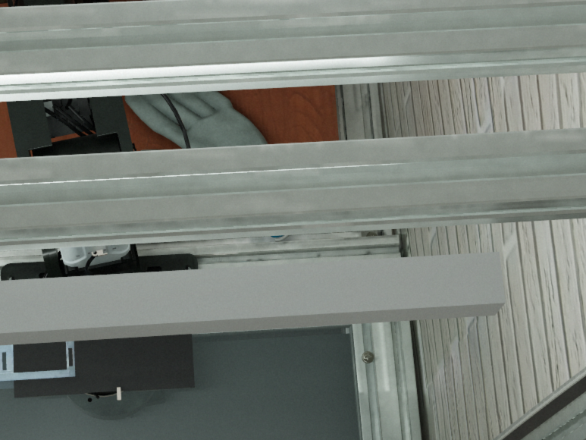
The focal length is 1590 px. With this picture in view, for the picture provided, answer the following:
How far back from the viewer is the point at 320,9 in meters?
0.644

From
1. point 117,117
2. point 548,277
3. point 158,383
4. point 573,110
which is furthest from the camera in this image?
point 158,383

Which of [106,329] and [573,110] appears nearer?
[106,329]

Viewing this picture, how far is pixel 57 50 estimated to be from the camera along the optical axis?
2.072 ft

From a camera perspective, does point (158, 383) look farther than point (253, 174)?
Yes

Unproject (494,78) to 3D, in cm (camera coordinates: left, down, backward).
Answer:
(-15.2, -10.7, -120.0)

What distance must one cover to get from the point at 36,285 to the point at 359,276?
13.3cm

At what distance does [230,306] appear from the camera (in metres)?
0.653

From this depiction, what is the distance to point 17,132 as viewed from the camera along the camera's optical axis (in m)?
1.242

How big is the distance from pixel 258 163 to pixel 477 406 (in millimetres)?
746

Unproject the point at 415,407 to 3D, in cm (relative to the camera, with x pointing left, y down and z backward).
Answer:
(-12.3, 18.9, -161.0)

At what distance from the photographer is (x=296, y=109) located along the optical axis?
1.699 metres

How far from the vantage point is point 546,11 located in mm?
659

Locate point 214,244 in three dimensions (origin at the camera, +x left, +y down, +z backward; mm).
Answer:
(82, 26, -1670)

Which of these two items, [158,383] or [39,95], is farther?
[158,383]

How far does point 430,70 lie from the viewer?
66.1 centimetres

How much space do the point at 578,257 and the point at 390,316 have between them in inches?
13.83

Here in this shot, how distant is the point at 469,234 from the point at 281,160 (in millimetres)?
712

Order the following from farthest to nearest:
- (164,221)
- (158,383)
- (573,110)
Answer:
1. (158,383)
2. (573,110)
3. (164,221)

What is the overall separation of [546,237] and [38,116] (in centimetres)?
42.3

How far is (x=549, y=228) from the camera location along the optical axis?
3.469ft

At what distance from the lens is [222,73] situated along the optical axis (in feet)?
2.110

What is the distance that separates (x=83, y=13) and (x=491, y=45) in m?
0.165
